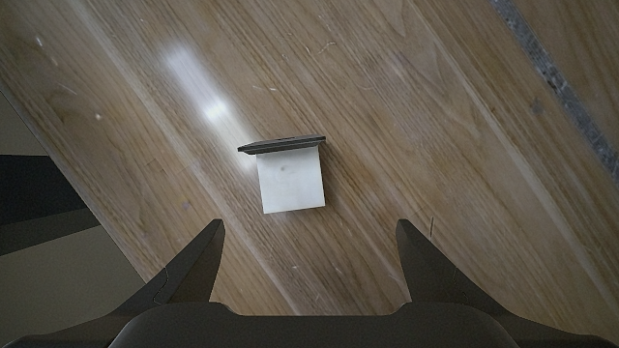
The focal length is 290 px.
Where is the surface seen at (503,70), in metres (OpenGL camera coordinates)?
(0.202, 0.108, -0.300)

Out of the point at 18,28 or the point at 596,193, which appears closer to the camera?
the point at 18,28

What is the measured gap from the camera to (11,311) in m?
1.16

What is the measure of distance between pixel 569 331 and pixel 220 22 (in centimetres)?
49.5

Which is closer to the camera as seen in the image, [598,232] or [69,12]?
[69,12]

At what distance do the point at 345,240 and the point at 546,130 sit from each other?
0.24 meters

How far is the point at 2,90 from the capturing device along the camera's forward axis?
0.29 metres

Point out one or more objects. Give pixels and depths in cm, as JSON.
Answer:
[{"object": "black keycard holder", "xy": [248, 149], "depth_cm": 19.9}]

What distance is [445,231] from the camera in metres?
0.30

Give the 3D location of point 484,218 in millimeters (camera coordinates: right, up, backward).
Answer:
(186, -48, -306)

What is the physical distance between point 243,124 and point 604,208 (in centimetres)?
39.5

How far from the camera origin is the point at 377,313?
0.31m

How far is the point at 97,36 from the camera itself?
28.8 centimetres

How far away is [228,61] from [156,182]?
0.14 metres

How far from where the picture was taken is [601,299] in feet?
1.02

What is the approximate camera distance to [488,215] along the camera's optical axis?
0.31 metres

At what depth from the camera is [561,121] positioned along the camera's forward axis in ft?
1.00
